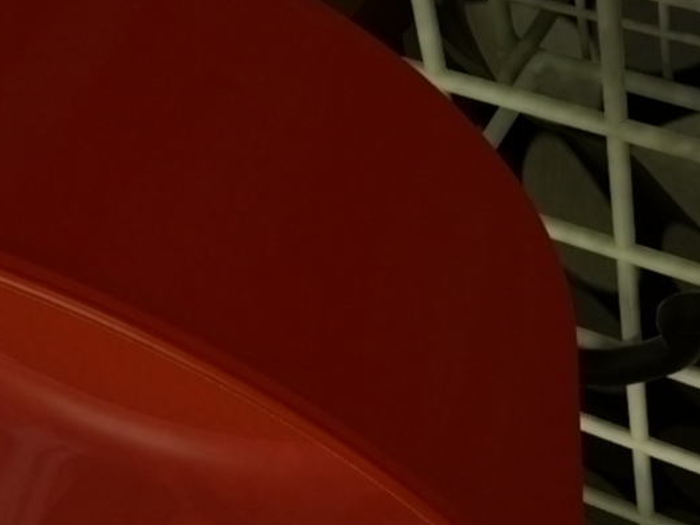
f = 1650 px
From the camera's point of view, how much farther is the spot at (x=655, y=291) than the spot at (x=578, y=237), in inches? No need to be exact. Digits only. -> 28
From the camera's point of view, how much farther is the spot at (x=545, y=159) than the spot at (x=611, y=47), in inches? No need to be exact. Digits only. -> 30
From the camera's point of view, how much farther is the spot at (x=557, y=138) than the spot at (x=496, y=145), in inches? No need to be exact. Digits only. -> 18
Report the depth value at the spot at (x=664, y=423). (in inches) No need to be exact. Digits only. -> 42
